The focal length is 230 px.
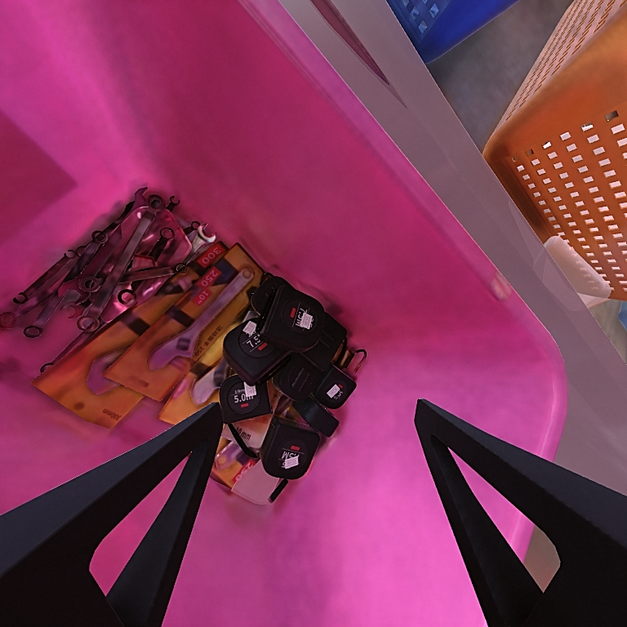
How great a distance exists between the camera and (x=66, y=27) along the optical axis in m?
0.17

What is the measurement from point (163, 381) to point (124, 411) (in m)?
0.06

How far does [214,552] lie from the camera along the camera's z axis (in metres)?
0.27

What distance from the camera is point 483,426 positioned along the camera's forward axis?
0.799 ft

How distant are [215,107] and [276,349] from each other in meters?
0.27

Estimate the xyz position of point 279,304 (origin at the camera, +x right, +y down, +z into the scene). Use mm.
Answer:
(-47, -13, 327)

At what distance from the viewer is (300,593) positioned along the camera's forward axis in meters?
0.27

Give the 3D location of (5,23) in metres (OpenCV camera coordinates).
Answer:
(-0.202, -0.190, 0.154)

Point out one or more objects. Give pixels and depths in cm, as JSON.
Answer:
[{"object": "wrench pack", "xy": [215, 286], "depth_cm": 36.5}, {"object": "black tape measure", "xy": [331, 383], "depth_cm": 40.4}, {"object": "spanner", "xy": [140, 277], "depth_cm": 32.9}, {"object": "orange basket", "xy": [596, 33], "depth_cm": 13.2}]

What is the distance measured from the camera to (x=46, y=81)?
189mm

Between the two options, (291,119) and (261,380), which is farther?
(261,380)

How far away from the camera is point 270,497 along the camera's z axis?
34.5 cm

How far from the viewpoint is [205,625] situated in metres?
0.21

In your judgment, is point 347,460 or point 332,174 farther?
point 347,460

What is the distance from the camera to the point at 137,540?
0.23 m

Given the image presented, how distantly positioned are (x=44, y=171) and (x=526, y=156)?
16.97 inches

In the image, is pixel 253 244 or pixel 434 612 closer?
pixel 434 612

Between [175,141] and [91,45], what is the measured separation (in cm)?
7.6
